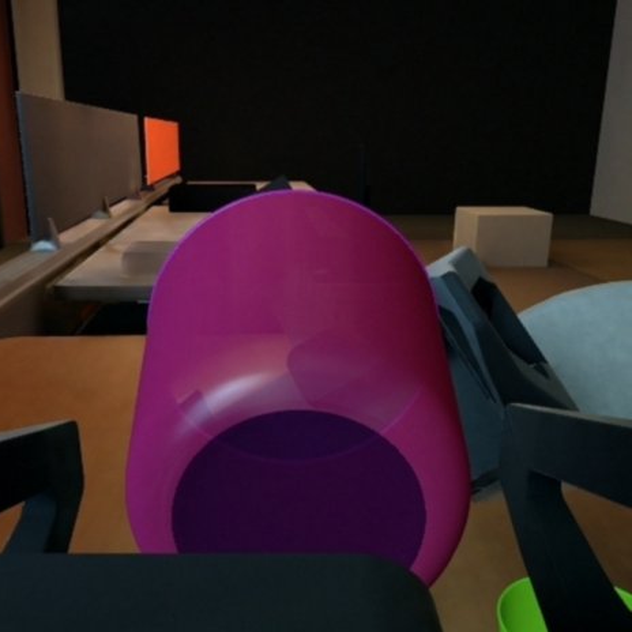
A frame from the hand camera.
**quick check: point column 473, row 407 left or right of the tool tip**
The answer is right.

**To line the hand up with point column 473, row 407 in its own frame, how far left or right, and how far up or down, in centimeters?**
The in-plane displacement from the gripper axis to point column 473, row 407 amounts to 6.4 centimeters right and 4.2 centimeters down.

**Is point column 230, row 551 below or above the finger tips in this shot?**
In the shot, point column 230, row 551 is below the finger tips.

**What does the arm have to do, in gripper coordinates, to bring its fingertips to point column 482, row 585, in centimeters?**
Move the gripper 13.7 centimeters right, 26.4 centimeters down and 28.0 centimeters forward.

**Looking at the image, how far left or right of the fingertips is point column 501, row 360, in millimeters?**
Around 50 millimeters right.

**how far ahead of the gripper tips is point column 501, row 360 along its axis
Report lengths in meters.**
Roughly 0.038 meters ahead of the tips.

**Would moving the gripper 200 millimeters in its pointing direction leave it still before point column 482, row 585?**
yes

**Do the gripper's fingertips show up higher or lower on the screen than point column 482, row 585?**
The gripper's fingertips are higher in the 2D image.

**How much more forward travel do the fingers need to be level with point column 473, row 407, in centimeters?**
Roughly 10.4 centimeters ahead of the tips.

